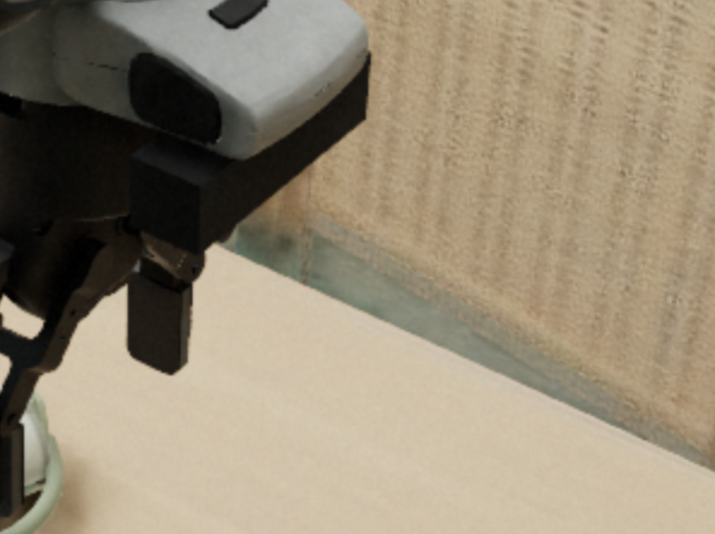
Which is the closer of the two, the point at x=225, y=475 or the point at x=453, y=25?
The point at x=225, y=475.
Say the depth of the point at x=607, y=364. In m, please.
2.58 metres.
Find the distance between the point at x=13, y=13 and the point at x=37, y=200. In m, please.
0.14 metres.
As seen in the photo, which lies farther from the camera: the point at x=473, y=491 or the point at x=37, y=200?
The point at x=473, y=491.
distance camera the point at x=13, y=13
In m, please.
0.79 metres.
